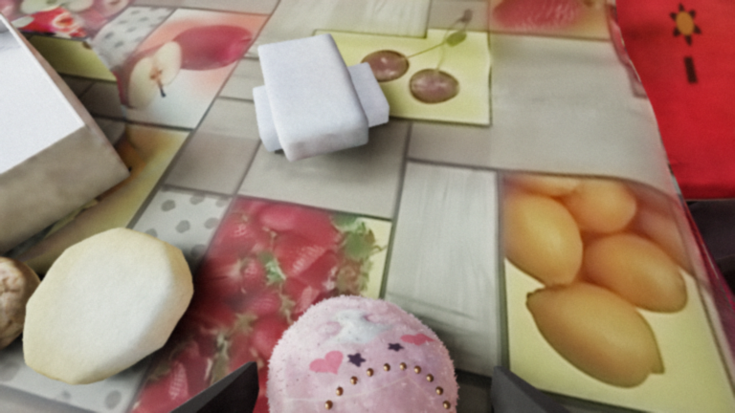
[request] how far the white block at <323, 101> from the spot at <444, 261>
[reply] 0.114 metres.
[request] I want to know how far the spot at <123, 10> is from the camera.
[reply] 0.284 metres.
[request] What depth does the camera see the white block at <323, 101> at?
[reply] 0.157 metres.
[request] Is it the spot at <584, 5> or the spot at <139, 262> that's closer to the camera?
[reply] The spot at <139, 262>.
